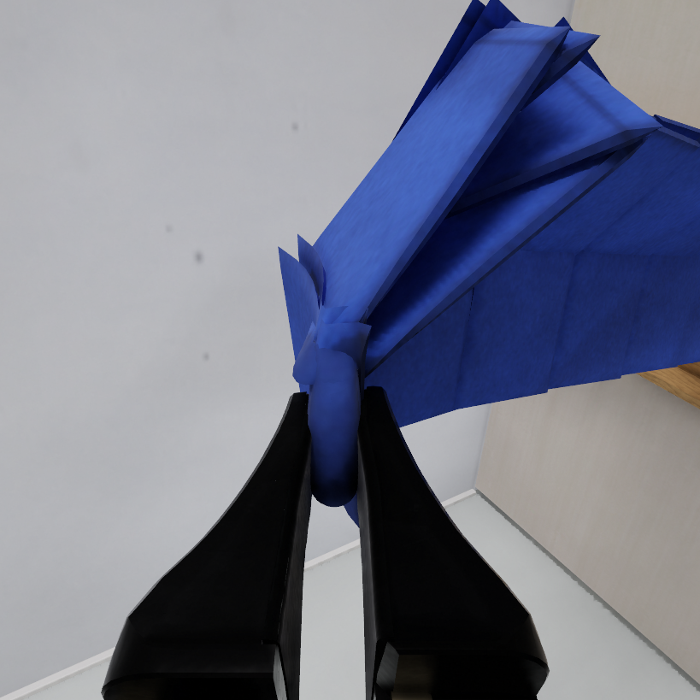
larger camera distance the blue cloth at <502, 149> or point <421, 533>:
the blue cloth at <502, 149>
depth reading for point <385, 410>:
12.9 centimetres
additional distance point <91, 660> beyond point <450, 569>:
51.2 centimetres
